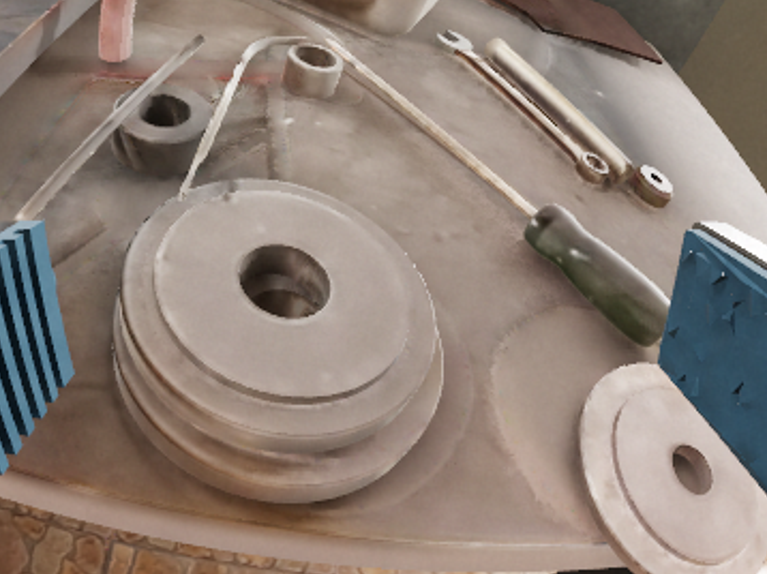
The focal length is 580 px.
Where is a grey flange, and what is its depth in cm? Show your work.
Position in the image: (296, 236)
Opposite edges: (128, 243), (417, 388)
Size in pixels = √((417 - 128)² + (388 - 243)²) = 323 px
Actual size ≈ 9.5 cm
Distance from the camera = focal length × actual size / size in pixels = 580 × 9.5 / 323 = 17.1 cm
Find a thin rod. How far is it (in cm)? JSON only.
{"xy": [67, 172], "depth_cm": 17.3}
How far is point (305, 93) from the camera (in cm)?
29.4
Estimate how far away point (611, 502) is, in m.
0.177
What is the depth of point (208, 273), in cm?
16.0
